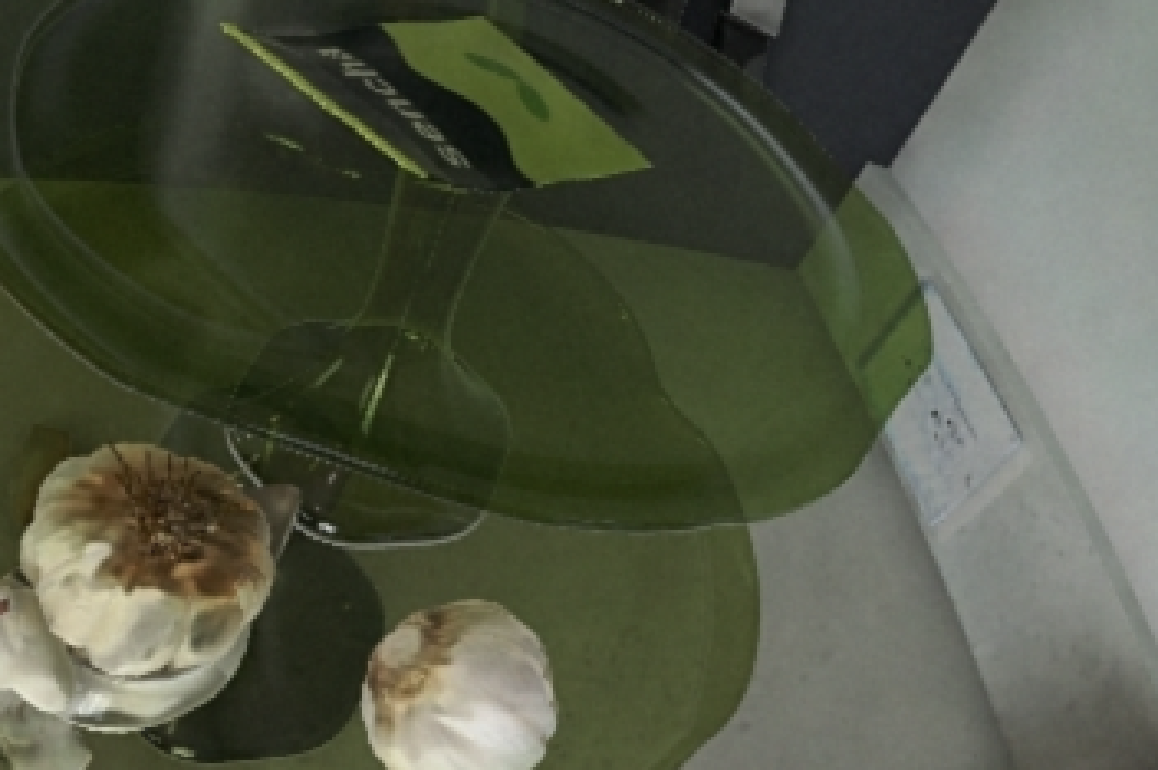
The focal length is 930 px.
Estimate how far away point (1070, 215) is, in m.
0.409
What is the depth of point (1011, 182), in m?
0.448
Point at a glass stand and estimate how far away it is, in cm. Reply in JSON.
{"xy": [557, 317], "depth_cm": 15.0}
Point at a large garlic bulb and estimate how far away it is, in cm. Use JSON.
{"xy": [146, 590], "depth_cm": 16.5}
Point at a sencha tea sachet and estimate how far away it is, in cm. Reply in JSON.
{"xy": [504, 129], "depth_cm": 17.5}
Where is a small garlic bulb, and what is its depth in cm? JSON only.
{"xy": [495, 705], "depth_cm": 19.3}
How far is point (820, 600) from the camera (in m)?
0.448
